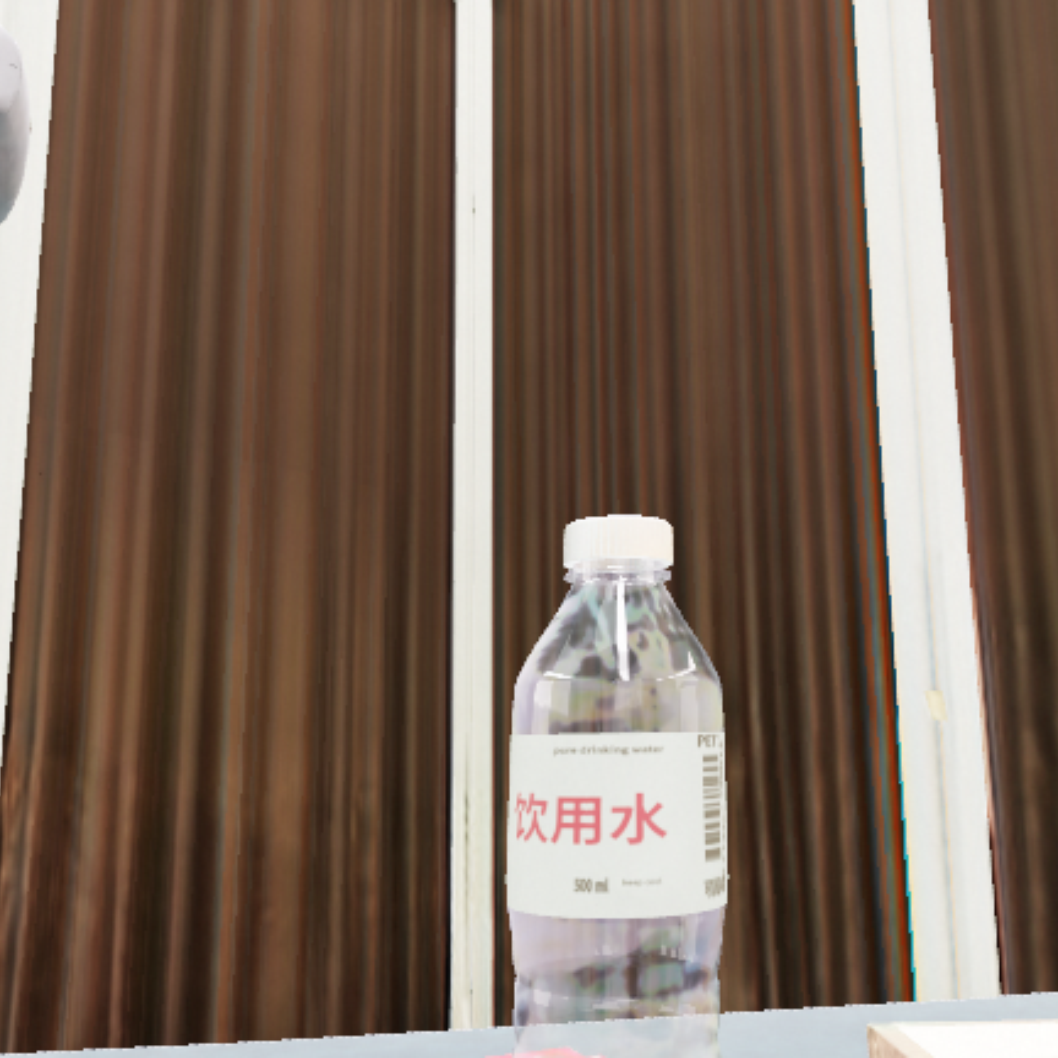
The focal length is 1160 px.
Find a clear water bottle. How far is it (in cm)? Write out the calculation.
Pixel: (650, 802)
Edge pixels: (509, 808), (724, 808)
Size in pixels = 724 − 509 = 215 px
True size ≈ 5.7 cm
Distance = focal length × true size / size in pixels = 1160 × 5.7 / 215 = 30.8 cm
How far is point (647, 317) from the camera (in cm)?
110.0
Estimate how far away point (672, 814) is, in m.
0.295
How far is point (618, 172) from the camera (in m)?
1.154
